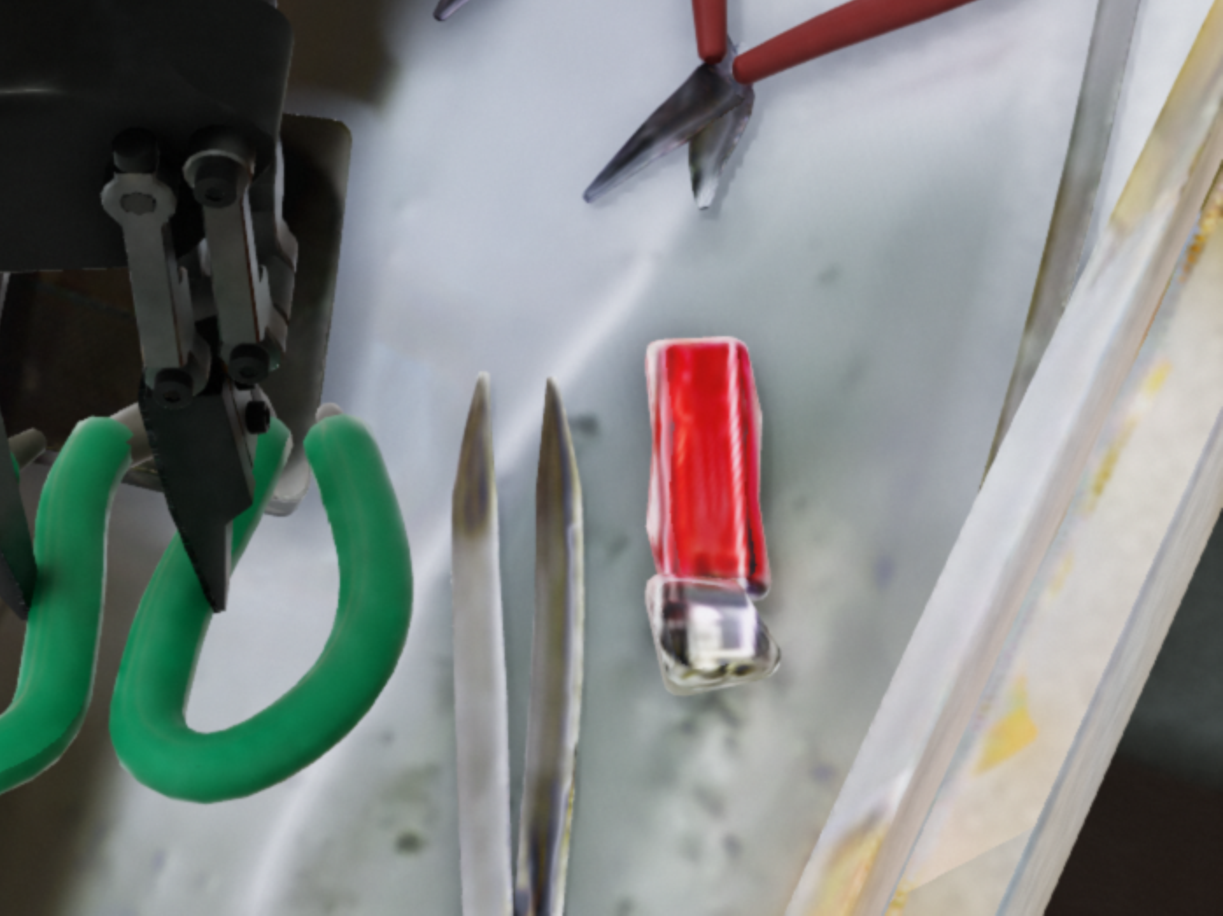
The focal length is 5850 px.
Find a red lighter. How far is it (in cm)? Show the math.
Position in the image: (719, 414)
Opposite edges: (689, 338), (718, 689)
Size in the image = sqrt((718 - 689)^2 + (689 - 338)^2) = 352 px
Real size: about 7.5 cm
Distance = focal length * real size / size in the image = 5850 * 7.5 / 352 = 124.6 cm
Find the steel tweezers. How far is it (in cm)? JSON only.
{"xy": [479, 514], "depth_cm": 120.2}
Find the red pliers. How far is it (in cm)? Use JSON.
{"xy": [726, 114], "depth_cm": 123.1}
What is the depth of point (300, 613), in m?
1.20
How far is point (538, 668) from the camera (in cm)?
119.3
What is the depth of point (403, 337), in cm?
121.7
